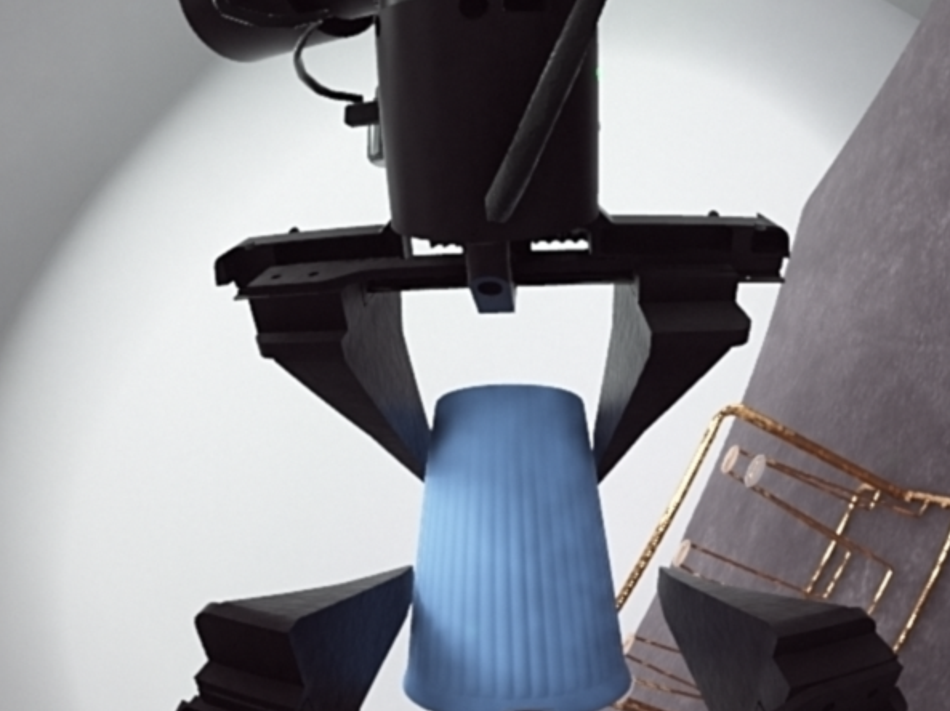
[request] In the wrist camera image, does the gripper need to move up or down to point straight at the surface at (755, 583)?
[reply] Down, in the image.
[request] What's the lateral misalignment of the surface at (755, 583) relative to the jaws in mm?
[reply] For the surface at (755, 583): 232 millimetres right.
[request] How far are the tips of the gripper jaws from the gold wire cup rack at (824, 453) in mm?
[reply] 234 millimetres from the fingertips.
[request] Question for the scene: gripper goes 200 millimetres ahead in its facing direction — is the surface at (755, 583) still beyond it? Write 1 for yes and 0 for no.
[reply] 1
